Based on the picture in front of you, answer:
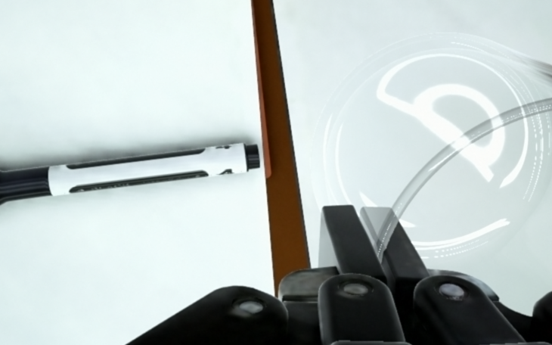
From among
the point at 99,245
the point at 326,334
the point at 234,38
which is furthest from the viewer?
the point at 99,245

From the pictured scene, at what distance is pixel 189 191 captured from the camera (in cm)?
27.8

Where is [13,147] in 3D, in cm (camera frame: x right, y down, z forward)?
(-9.5, -0.9, 26.4)

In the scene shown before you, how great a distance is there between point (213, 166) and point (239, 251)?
43mm

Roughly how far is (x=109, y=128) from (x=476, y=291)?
17.1cm

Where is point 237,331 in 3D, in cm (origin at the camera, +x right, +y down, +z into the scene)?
(-0.6, 2.4, 11.1)

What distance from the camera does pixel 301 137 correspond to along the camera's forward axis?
0.277m

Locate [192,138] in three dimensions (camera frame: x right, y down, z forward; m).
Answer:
(-0.031, -0.012, 0.271)

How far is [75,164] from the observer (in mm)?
262

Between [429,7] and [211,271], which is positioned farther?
[211,271]

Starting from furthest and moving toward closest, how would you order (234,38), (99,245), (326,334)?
1. (99,245)
2. (234,38)
3. (326,334)

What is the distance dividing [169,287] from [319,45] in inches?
4.35

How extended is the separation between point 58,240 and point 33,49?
7.4cm

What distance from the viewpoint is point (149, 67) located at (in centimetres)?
26.0

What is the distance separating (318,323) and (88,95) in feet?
0.534

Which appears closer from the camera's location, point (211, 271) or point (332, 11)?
point (332, 11)

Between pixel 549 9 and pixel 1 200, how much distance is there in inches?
8.17

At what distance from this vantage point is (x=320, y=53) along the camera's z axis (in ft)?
0.872

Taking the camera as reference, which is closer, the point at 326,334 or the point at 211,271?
the point at 326,334

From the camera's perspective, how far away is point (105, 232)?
0.280 metres

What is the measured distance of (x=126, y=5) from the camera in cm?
25.1

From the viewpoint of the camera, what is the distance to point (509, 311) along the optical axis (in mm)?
131

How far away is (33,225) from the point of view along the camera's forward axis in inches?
10.84
